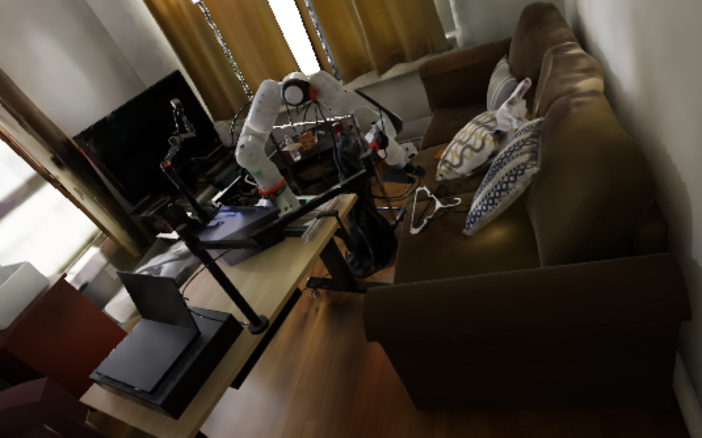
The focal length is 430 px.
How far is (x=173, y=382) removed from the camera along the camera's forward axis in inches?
52.61

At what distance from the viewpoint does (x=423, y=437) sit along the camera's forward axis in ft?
5.73

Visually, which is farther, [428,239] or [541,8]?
[541,8]

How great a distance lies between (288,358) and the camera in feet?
7.76

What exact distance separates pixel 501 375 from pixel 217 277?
1.09 metres

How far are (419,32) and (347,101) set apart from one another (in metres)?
1.69

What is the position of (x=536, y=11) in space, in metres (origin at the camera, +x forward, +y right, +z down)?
(2.515, 1.071, -1.193)

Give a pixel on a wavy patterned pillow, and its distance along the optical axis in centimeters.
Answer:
(457,159), 217.6 centimeters

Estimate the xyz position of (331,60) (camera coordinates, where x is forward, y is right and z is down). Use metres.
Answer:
(2.210, -0.095, -0.788)

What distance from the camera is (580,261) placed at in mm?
1366

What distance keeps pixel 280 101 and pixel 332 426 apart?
4.775 ft

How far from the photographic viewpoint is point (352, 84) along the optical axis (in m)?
3.56

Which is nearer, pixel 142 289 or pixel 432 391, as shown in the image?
pixel 142 289

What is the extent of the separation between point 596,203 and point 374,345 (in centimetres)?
134.4

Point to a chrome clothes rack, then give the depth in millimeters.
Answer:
(328, 54), 2192 millimeters

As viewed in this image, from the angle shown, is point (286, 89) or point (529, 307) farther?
point (286, 89)

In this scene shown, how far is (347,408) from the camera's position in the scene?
198.8 cm

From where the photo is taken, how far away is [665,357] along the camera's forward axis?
1.32m

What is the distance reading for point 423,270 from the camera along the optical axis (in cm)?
180.7

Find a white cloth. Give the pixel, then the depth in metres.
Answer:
(513, 112), 1.911 metres
